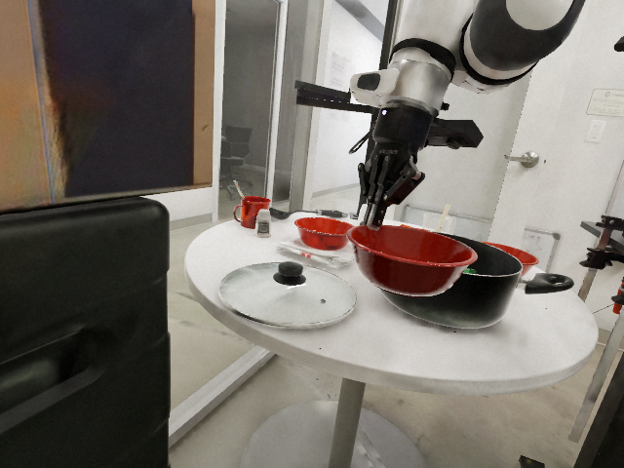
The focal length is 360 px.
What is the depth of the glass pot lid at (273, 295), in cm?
63.3
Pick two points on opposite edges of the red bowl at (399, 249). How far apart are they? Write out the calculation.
Real size: about 12.8 cm
Edges: (353, 251), (462, 272)
Size in the image = sqrt((462 - 353)^2 + (272 - 251)^2) = 111 px
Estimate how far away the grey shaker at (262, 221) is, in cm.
95.1
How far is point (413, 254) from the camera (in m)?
0.522
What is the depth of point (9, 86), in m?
0.264
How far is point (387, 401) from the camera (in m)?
1.443
